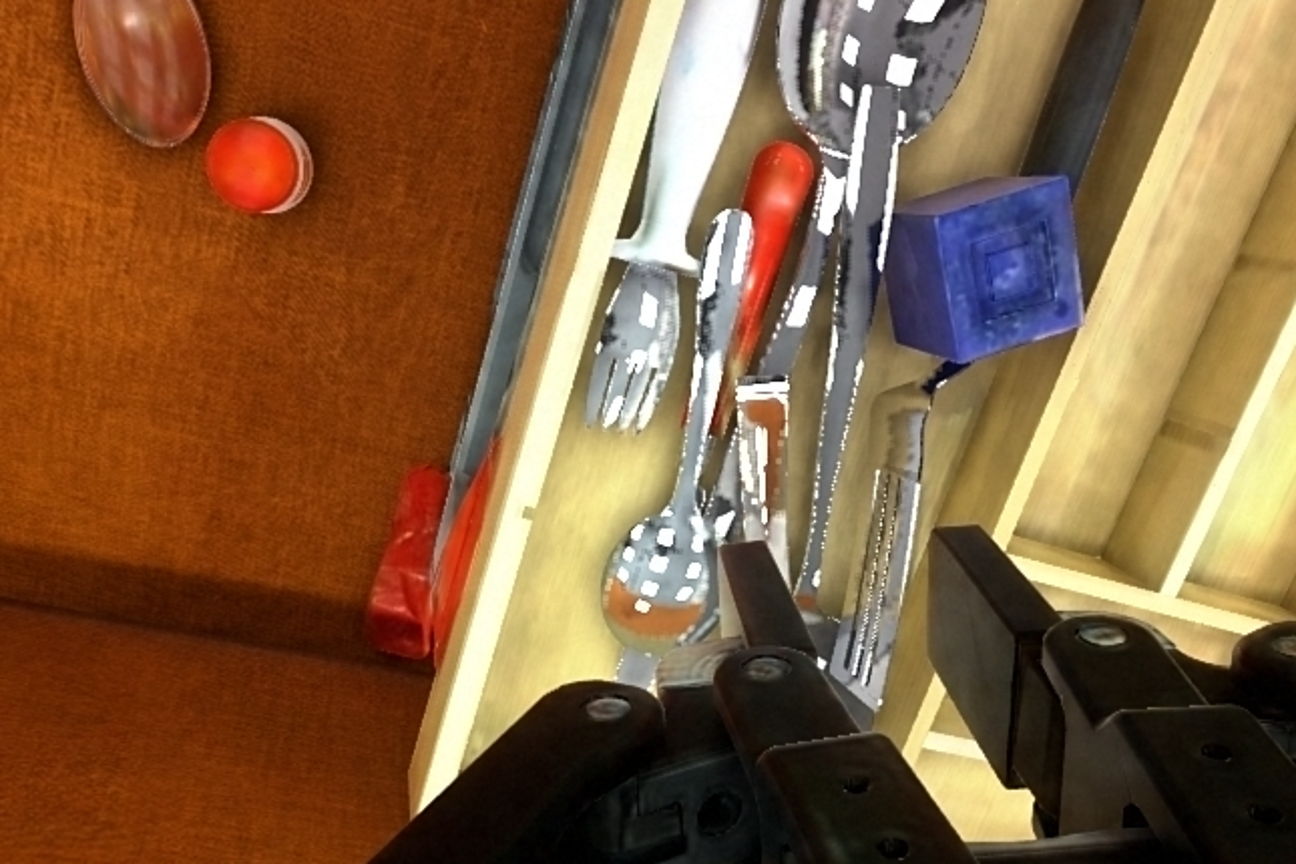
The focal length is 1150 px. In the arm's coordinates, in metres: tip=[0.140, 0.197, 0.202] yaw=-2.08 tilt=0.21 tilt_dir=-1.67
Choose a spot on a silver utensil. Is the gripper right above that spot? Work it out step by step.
Silver utensil: pixel (862, 179)
Spot straight below the gripper: (591, 406)
Offset right in the picture ≈ 0.079 m
Offset up in the picture ≈ 0.059 m
Picture right, in the arm's axes = (cos(yaw), sin(yaw)) = (cos(-2.08), sin(-2.08)) = (-0.487, -0.873)
Picture up, in the arm's axes = (-sin(yaw), cos(yaw)) = (0.873, -0.487)
Move = offset right * picture right + offset up * picture up = 0.079 * (-0.487, -0.873) + 0.059 * (0.873, -0.487) = (0.013, -0.098) m
New position = tip + move = (0.140, 0.197) + (0.013, -0.098) = (0.153, 0.099) m
Length of the move = sqrt(0.013^2 + (-0.098)^2) = 0.099 m
Lined up (within 0.02 m)? 0.099 >= 0.02, so no
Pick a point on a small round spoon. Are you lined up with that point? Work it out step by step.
Small round spoon: pixel (648, 581)
Spot straight below the gripper: (591, 406)
Offset right in the picture ≈ 0.011 m
Offset up in the picture ≈ -0.055 m
Picture right, in the arm's axes = (cos(yaw), sin(yaw)) = (cos(-2.08), sin(-2.08)) = (-0.487, -0.873)
Picture up, in the arm's axes = (-sin(yaw), cos(yaw)) = (0.873, -0.487)
Move = offset right * picture right + offset up * picture up = 0.011 * (-0.487, -0.873) + (-0.055) * (0.873, -0.487) = (-0.053, 0.017) m
New position = tip + move = (0.140, 0.197) + (-0.053, 0.017) = (0.087, 0.214) m
Length of the move = sqrt((-0.053)^2 + 0.017^2) = 0.056 m
Lined up (within 0.02 m)? 0.056 >= 0.02, so no
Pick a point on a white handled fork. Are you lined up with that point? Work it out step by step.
White handled fork: pixel (722, 55)
Spot straight below the gripper: (591, 406)
Offset right in the picture ≈ 0.040 m
Offset up in the picture ≈ 0.094 m
Picture right, in the arm's axes = (cos(yaw), sin(yaw)) = (cos(-2.08), sin(-2.08)) = (-0.487, -0.873)
Picture up, in the arm's axes = (-sin(yaw), cos(yaw)) = (0.873, -0.487)
Move = offset right * picture right + offset up * picture up = 0.040 * (-0.487, -0.873) + 0.094 * (0.873, -0.487) = (0.063, -0.081) m
New position = tip + move = (0.140, 0.197) + (0.063, -0.081) = (0.203, 0.116) m
Length of the move = sqrt(0.063^2 + (-0.081)^2) = 0.103 m
Lined up (within 0.02 m)? 0.103 >= 0.02, so no
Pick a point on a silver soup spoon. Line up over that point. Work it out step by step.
Silver soup spoon: pixel (758, 455)
Spot straight below the gripper: (591, 406)
Offset right in the picture ≈ 0.042 m
Offset up in the picture ≈ -0.014 m
Picture right, in the arm's axes = (cos(yaw), sin(yaw)) = (cos(-2.08), sin(-2.08)) = (-0.487, -0.873)
Picture up, in the arm's axes = (-sin(yaw), cos(yaw)) = (0.873, -0.487)
Move = offset right * picture right + offset up * picture up = 0.042 * (-0.487, -0.873) + (-0.014) * (0.873, -0.487) = (-0.033, -0.030) m
New position = tip + move = (0.140, 0.197) + (-0.033, -0.030) = (0.107, 0.167) m
Length of the move = sqrt((-0.033)^2 + (-0.030)^2) = 0.045 m
Lined up before moving (within 0.02 m)? 0.045 >= 0.02, so no
